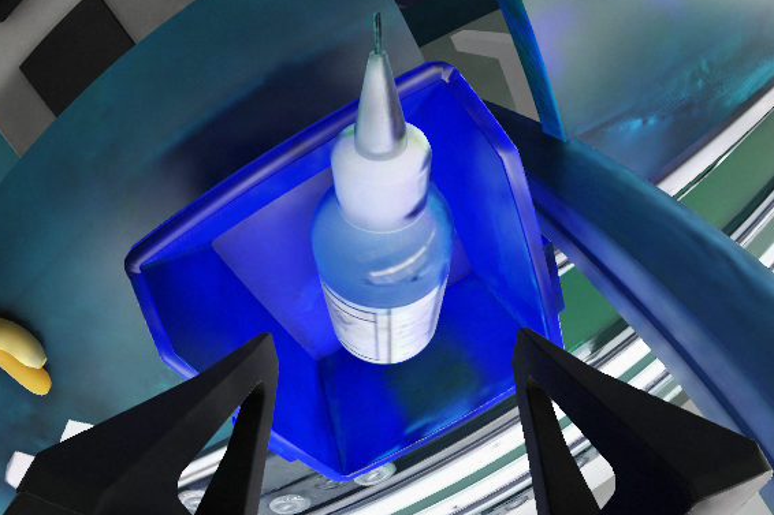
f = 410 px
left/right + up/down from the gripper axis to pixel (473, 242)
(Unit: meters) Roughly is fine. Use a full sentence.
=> The sideways and vertical offset from the gripper's axis to pixel (473, 242) is 0.04 m to the right and 0.02 m down.
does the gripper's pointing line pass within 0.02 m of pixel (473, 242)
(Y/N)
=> N
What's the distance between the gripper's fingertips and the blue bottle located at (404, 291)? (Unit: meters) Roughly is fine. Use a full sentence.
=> Distance from the claw tips to the blue bottle located at (404, 291) is estimated at 0.03 m.
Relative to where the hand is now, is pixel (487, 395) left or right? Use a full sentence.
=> In the photo, pixel (487, 395) is found to the right of the gripper.
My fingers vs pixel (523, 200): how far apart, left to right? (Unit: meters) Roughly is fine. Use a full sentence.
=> The side-to-side move that centers the gripper on pixel (523, 200) is 0.05 m to the right.
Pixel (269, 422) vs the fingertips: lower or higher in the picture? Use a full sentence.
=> In the picture, pixel (269, 422) appears lower than the fingertips.
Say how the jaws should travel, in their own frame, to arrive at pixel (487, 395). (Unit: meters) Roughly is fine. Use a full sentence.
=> In the tool frame, the offset from the fingertips to pixel (487, 395) is 0.05 m to the right, 0.08 m down and 0.05 m forward.
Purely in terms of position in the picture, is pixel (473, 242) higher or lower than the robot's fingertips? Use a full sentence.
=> Pixel (473, 242) is higher in the picture.
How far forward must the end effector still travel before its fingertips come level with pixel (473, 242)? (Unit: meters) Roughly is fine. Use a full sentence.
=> The axial distance from the jaws to pixel (473, 242) is 0.11 m.
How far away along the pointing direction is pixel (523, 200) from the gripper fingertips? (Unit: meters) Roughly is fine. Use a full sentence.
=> The along-axis distance from the fingertips to pixel (523, 200) works out to 0.04 m.
